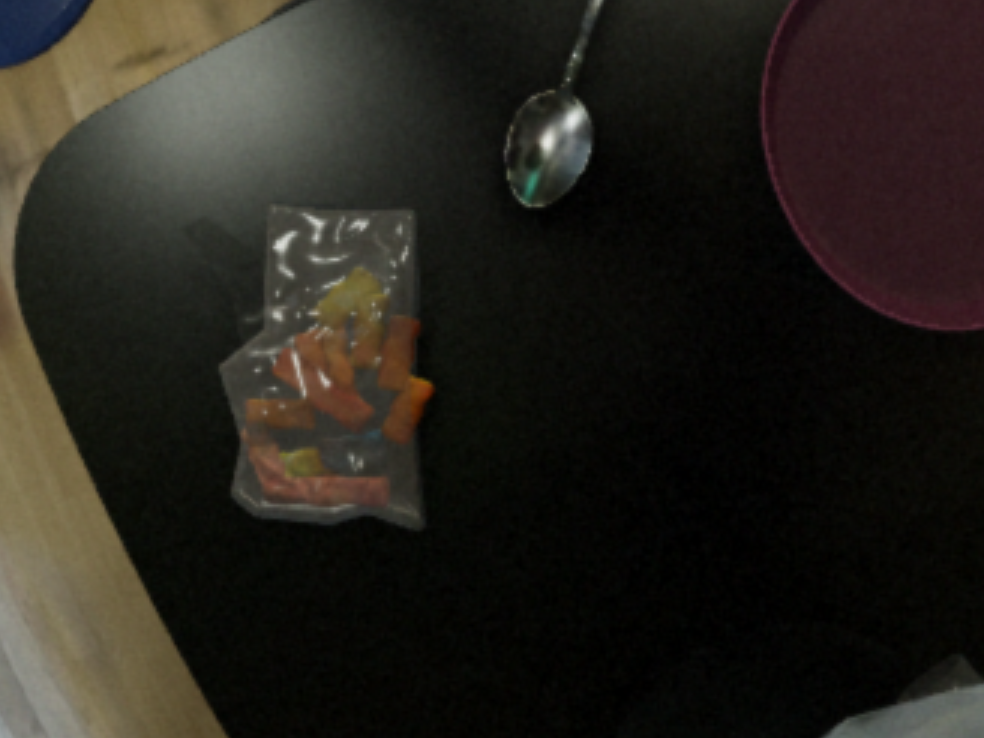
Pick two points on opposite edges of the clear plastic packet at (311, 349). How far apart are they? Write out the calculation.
True size ≈ 14.0 cm
Endpoints: (296, 204), (330, 524)
Size in the image = √((330 - 296)² + (524 - 204)²) = 322 px
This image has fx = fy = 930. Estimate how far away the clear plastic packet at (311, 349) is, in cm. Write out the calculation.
Distance = focal length × true size / size in the image = 930 × 14.0 / 322 = 40.4 cm
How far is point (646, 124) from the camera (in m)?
0.411
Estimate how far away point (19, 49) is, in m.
1.107
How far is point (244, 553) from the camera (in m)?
0.405
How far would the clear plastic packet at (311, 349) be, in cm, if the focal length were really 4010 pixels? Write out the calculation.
Distance = focal length × true size / size in the image = 4010 × 14.0 / 322 = 174.3 cm
